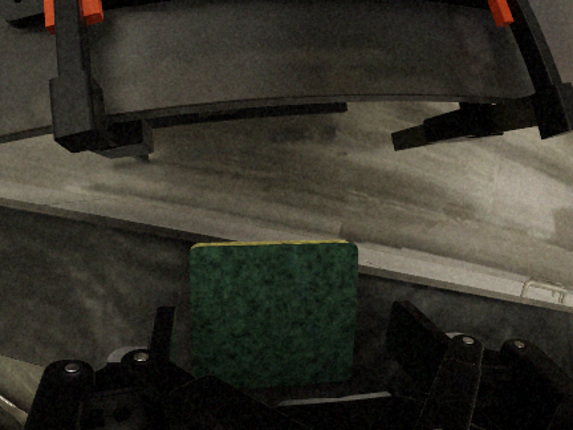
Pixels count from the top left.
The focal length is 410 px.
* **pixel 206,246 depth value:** 17.7 centimetres.
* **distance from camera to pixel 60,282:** 17.6 centimetres.
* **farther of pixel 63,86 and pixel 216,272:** Pixel 216,272.
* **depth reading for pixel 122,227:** 18.3 centimetres.
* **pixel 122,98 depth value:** 18.5 centimetres.
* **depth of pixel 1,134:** 17.2 centimetres.
